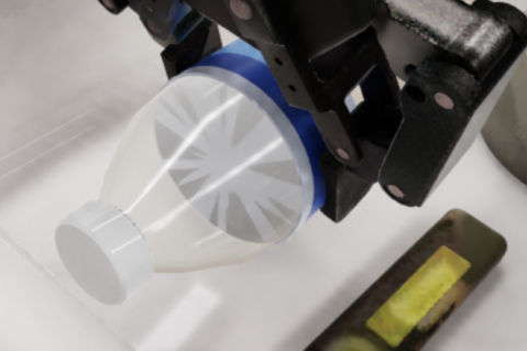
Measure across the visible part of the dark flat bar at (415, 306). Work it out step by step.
Real span ≈ 2.6 cm
Edges: (383, 272), (438, 330)
Span in pixels = √((438 − 383)² + (330 − 272)²) = 80 px
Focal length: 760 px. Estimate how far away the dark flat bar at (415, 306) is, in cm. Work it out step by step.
Depth = focal length × real span / span in pixels = 760 × 2.6 / 80 = 24.7 cm
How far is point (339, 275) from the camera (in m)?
0.269
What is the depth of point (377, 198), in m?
0.300
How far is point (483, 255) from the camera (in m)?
0.267
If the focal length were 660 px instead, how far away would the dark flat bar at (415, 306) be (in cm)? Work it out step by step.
Depth = focal length × real span / span in pixels = 660 × 2.6 / 80 = 21.4 cm
